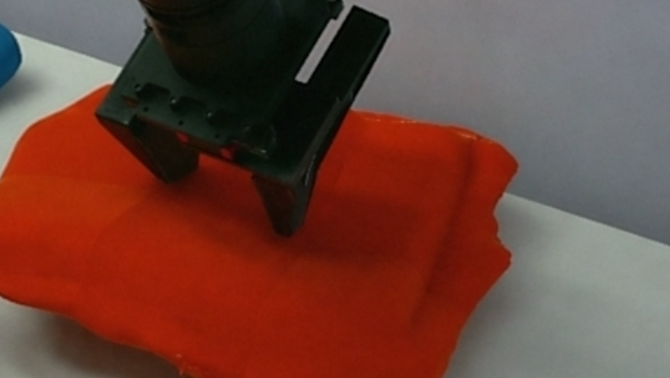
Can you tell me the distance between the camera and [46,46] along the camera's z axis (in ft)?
3.217

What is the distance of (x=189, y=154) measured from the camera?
705mm

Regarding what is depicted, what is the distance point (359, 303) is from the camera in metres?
0.602

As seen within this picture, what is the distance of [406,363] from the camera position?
595 millimetres

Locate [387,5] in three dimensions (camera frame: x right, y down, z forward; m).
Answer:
(0.032, -0.114, 0.861)

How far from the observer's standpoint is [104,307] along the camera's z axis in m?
0.603

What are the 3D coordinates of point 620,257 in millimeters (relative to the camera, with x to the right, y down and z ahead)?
(161, 39, 778)

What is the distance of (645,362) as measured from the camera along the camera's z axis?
0.686 meters

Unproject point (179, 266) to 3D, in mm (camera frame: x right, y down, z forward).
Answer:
(-70, 35, 611)

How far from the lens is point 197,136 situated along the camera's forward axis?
2.035ft

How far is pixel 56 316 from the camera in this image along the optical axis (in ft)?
2.224

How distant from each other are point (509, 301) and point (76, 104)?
27.1cm

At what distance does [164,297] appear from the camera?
0.603 meters

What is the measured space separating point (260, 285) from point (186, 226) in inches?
2.22

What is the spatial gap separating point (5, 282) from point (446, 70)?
34.8 centimetres
